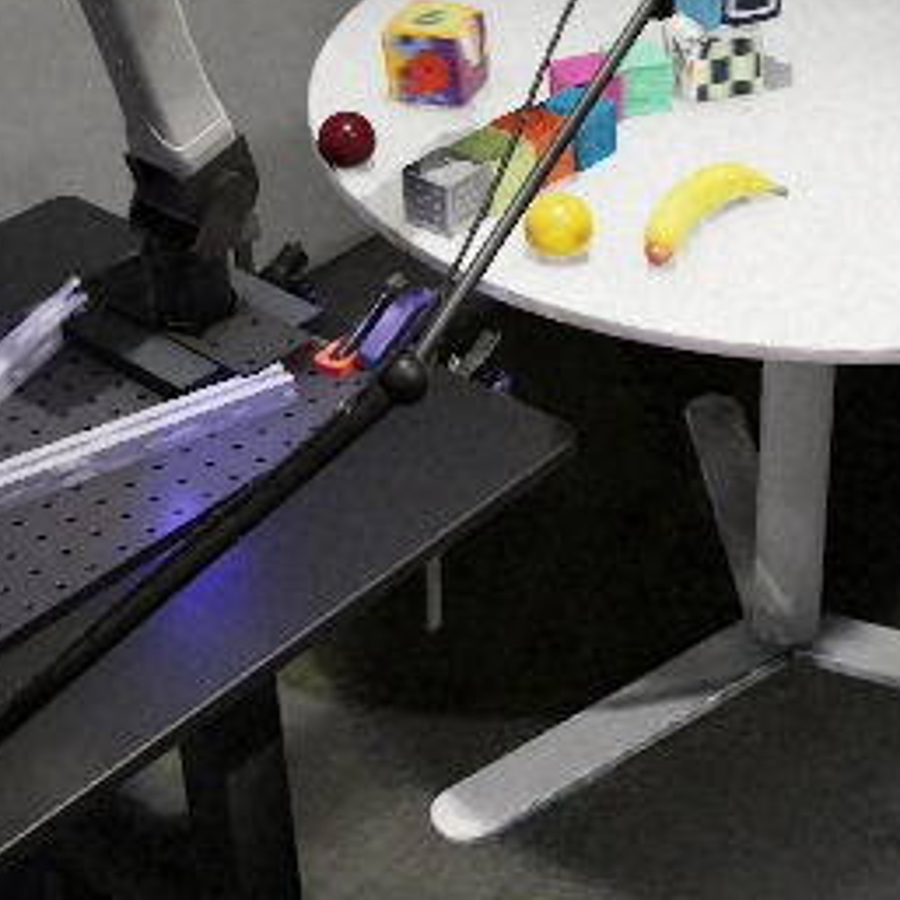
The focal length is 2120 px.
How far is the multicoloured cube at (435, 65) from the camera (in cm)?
208.0
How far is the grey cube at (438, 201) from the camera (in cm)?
186.8
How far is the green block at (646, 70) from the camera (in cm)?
209.2
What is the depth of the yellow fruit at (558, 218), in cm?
177.2
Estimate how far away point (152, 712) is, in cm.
130.2
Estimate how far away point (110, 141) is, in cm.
276.0
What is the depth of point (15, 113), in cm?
262.1
